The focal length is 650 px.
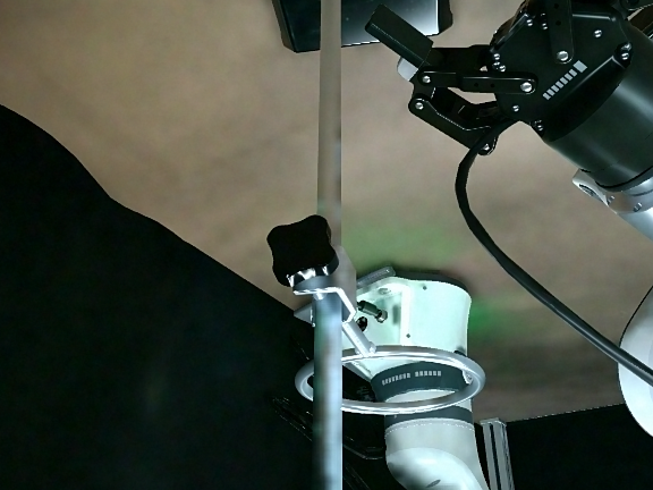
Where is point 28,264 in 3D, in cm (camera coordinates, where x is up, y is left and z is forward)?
(-1.8, 26.4, 58.3)

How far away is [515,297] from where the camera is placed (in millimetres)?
920

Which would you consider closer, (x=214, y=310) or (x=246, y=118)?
(x=246, y=118)

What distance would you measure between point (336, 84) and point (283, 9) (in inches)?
9.71

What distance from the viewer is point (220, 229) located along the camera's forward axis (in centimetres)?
77.4

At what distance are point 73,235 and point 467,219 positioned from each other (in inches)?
18.73

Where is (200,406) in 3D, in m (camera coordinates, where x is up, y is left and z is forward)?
(-0.184, 0.144, 0.742)

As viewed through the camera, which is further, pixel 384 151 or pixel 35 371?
pixel 384 151

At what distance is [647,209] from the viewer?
0.343 meters

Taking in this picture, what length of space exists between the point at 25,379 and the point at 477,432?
110.0 cm

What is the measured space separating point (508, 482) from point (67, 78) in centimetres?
118.1

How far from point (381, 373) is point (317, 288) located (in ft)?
2.094

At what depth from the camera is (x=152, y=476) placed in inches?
25.93

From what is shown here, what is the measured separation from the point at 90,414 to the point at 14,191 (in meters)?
0.219

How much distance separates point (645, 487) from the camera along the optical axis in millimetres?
1260

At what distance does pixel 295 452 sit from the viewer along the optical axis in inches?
34.36

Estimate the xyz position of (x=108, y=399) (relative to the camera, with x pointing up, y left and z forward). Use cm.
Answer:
(-15.2, 21.4, 64.1)

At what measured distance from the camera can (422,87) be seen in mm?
384

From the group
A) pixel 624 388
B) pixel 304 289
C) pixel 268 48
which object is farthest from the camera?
pixel 268 48

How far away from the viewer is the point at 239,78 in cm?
56.3

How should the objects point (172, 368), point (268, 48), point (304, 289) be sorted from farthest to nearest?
point (172, 368), point (268, 48), point (304, 289)

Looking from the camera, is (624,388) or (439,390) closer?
(624,388)

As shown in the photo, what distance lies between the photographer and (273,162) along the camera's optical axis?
0.666m
